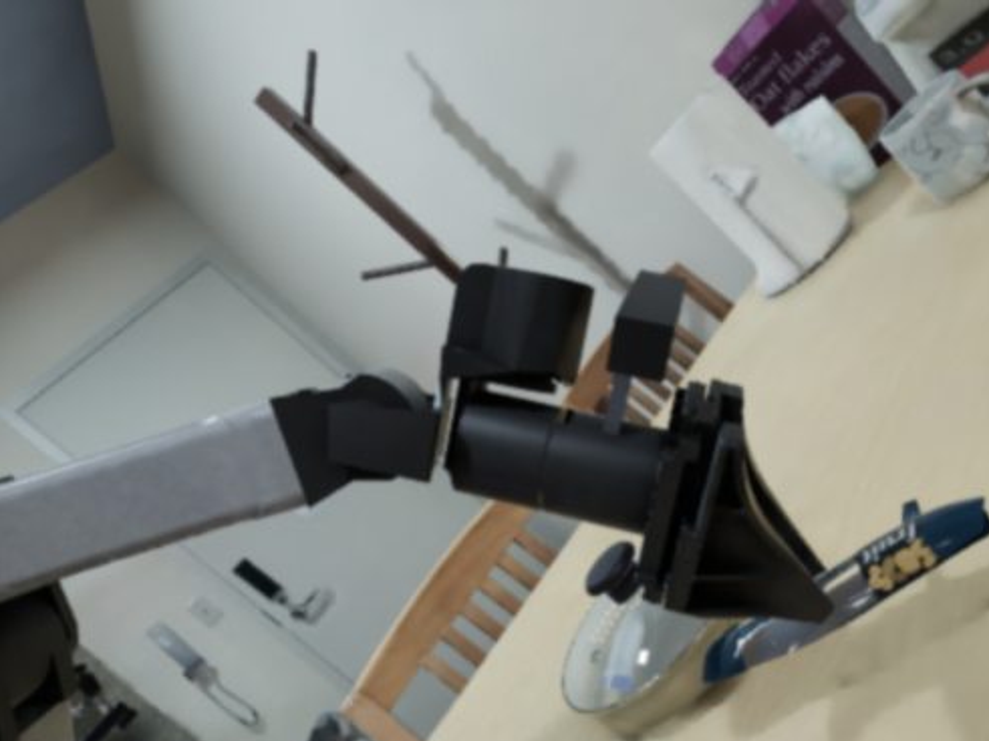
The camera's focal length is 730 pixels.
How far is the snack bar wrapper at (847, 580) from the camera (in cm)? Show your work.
Real size ≈ 17.2 cm
Endpoints: (703, 671), (984, 495)
Apparent size = √((984 − 703)² + (671 − 495)²) = 332 px
Distance = focal length × real size ÷ apparent size = 730 × 17.2 ÷ 332 = 37.8 cm
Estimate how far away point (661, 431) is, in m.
0.370
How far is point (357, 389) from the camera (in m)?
0.352
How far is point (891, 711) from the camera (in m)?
0.362
